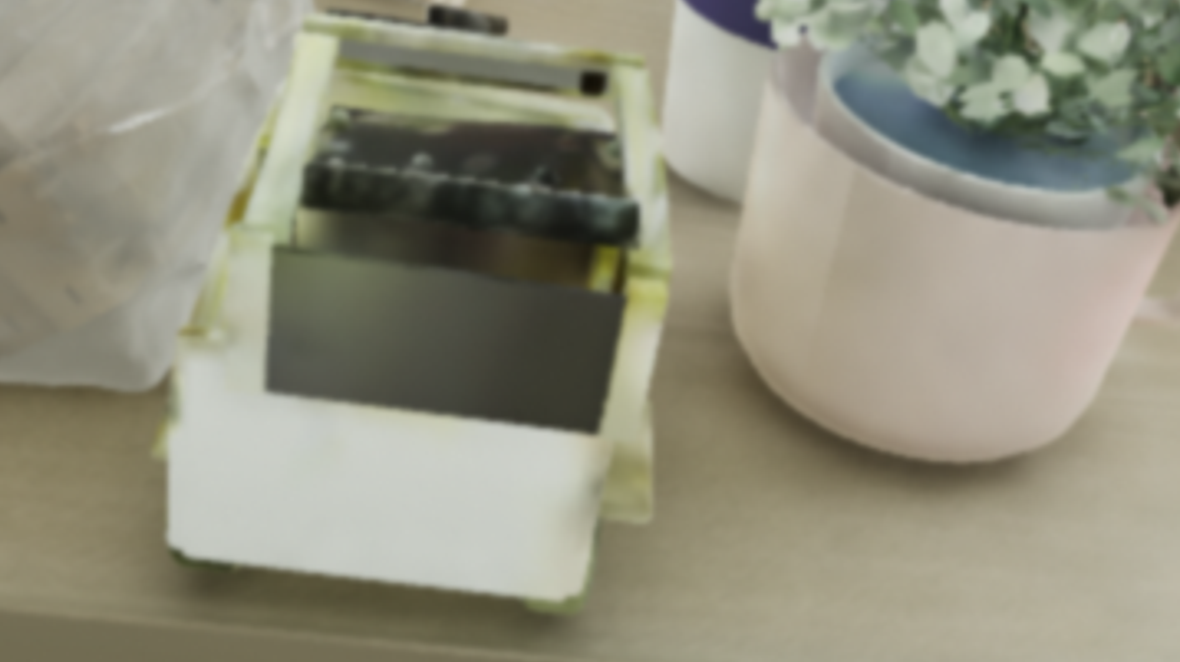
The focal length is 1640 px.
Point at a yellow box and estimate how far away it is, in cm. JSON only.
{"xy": [364, 314], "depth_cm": 32.5}
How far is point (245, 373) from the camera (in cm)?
33.1
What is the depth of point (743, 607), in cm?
41.9
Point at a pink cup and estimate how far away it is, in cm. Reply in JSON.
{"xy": [819, 301], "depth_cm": 45.7}
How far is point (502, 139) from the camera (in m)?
0.365
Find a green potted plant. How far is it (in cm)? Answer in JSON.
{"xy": [977, 123], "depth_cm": 47.2}
